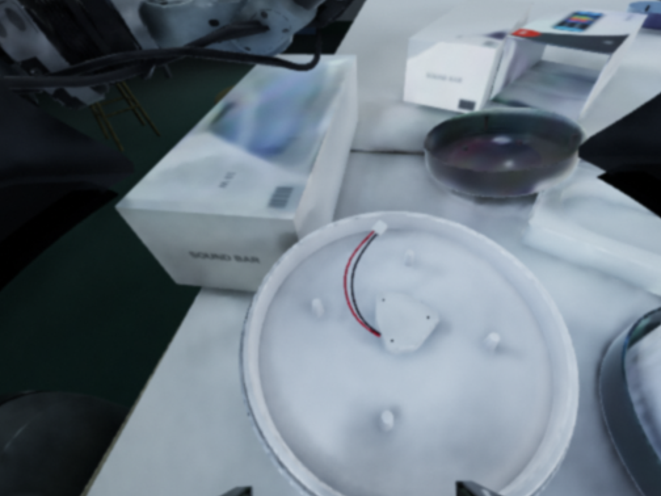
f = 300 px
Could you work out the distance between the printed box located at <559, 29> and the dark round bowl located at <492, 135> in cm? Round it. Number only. 24
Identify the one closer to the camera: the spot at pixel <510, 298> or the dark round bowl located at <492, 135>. spot at pixel <510, 298>
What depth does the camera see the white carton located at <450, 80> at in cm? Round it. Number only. 47
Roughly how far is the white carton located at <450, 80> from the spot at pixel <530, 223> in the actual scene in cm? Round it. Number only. 31
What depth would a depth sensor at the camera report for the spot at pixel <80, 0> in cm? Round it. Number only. 18
